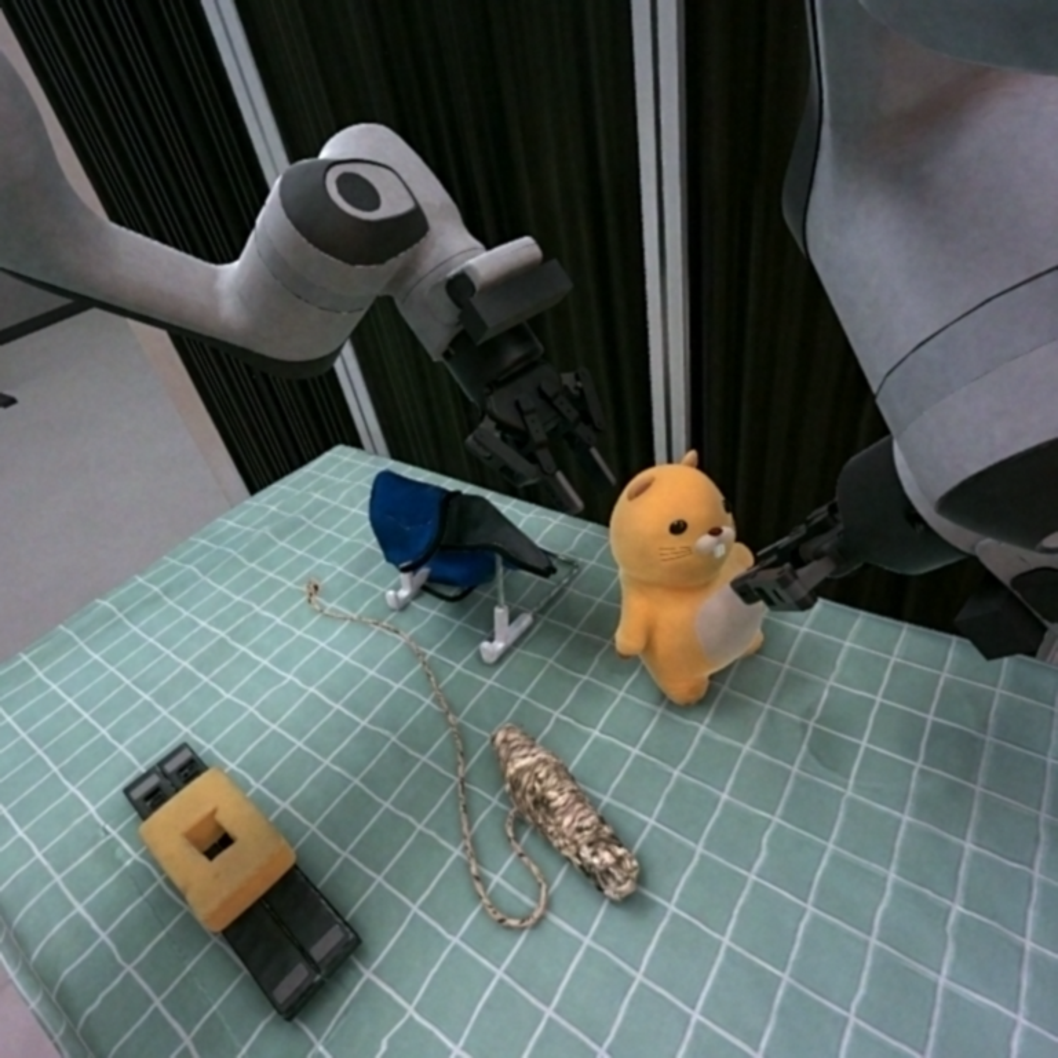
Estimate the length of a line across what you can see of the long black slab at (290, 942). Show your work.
Actual size ≈ 7.8 cm
Endpoints: (253, 902), (326, 981)
Size in the image = √((326 - 253)² + (981 - 902)²) = 108 px
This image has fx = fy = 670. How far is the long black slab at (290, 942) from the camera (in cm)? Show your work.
Distance from the camera = focal length · actual size / size in the image = 670 · 7.8 / 108 = 48.4 cm
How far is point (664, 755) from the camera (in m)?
0.533
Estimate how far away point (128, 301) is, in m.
0.463
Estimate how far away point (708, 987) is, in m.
0.408
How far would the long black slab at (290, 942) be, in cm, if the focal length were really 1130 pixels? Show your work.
Distance from the camera = focal length · actual size / size in the image = 1130 · 7.8 / 108 = 81.6 cm
